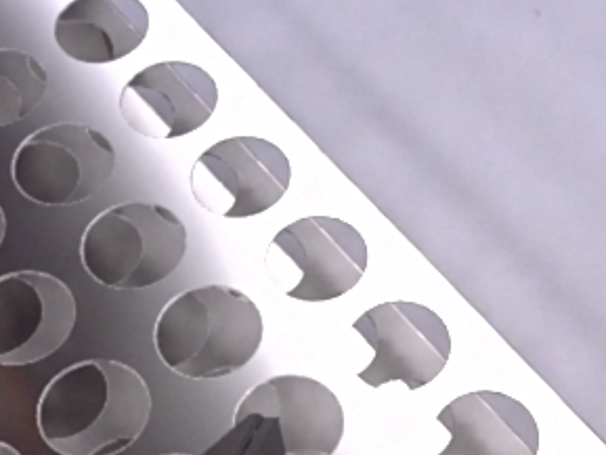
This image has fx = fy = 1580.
Which is nearer to us in this shot, the spot at pixel 107,294 or the spot at pixel 53,435?
a: the spot at pixel 107,294
b: the spot at pixel 53,435
a
depth from camera for the spot at pixel 217,217
a: 0.196 m
b: 0.291 m
c: 0.132 m
b
Is the spot at pixel 567,414 or the spot at pixel 99,252 the nearer one?
a: the spot at pixel 99,252
b: the spot at pixel 567,414
b
So how far away from us is the spot at pixel 542,302 in this picture?
a: 0.362 m
b: 0.240 m
c: 0.159 m
a
camera to the spot at pixel 196,217 distance pls
a: 0.291 m
b: 0.158 m
c: 0.538 m
d: 0.994 m
a
How far is it from the spot at pixel 217,217 over to the spot at pixel 542,302?
a: 0.205 m
b: 0.102 m
b
Measure how far the spot at pixel 53,435 and the spot at pixel 107,294 are from each other.
a: 0.115 m
b: 0.036 m
c: 0.065 m
d: 0.205 m
c
